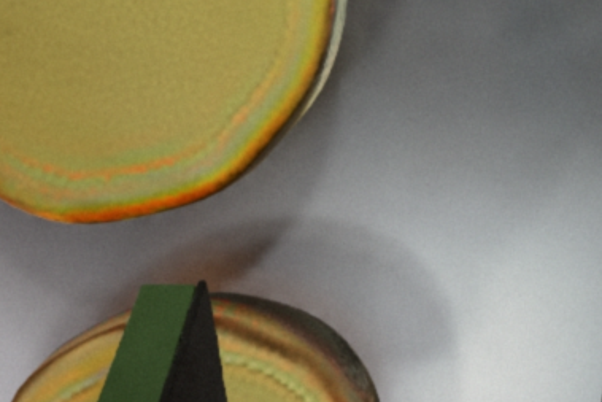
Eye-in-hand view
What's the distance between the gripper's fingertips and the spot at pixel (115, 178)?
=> 8.0 centimeters.
